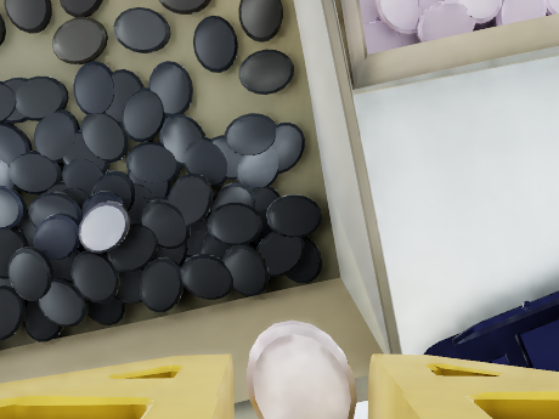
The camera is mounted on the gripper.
> I want to know how far the pale pink button seen at column 303, row 407 is from the camera.
1: 10.3 centimetres 2: 7.0 centimetres
2
> What's the range from the camera to the dark button seen at column 272, row 64?
1: 24.5 centimetres 2: 16.8 centimetres
2
> Of the two, point column 252, row 96 and point column 318, row 417, which one is farther back?
1: point column 252, row 96 2: point column 318, row 417
1
> Depth reading at point column 35, row 141?
1: 32.3 centimetres 2: 61.2 centimetres 3: 17.0 centimetres 4: 116.1 centimetres
3
> What is the depth value of point column 339, row 271?
1: 69.9 centimetres 2: 35.1 centimetres 3: 17.6 centimetres 4: 8.9 centimetres
3
